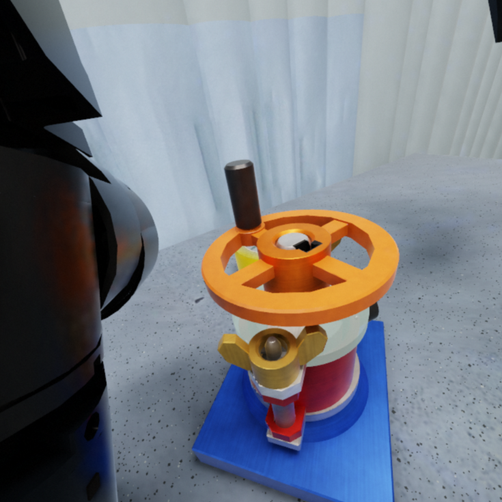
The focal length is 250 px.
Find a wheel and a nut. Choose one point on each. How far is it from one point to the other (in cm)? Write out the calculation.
Wheel: pixel (284, 275), depth ≈ 11.9 cm
Nut: pixel (244, 357), depth ≈ 10.9 cm
Gap in the image plane ≈ 4.0 cm
Depth gap = 11.9 - 10.9 = 1.0 cm
Straight-line distance = sqrt(gap in the image plane^2 + depth gap^2) = sqrt(4.0^2 + 1.0^2) = 4.1 cm
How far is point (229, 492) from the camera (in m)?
0.17
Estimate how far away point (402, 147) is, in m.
0.75
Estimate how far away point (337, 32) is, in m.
0.50
